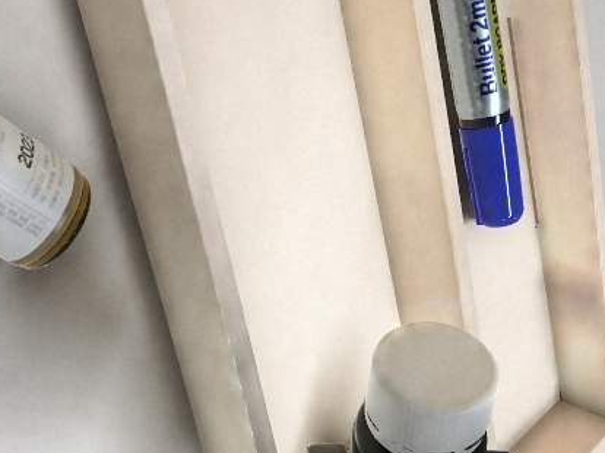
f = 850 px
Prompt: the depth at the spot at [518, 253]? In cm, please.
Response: The camera is separated from the spot at [518, 253] by 33 centimeters.

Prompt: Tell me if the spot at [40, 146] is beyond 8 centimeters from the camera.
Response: Yes.

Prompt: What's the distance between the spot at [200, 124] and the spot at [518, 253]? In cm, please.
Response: The spot at [518, 253] lies at a distance from the spot at [200, 124] of about 16 centimeters.

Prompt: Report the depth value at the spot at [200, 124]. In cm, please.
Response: The spot at [200, 124] appears at a camera distance of 22 centimeters.

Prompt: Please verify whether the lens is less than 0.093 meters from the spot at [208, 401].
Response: No.

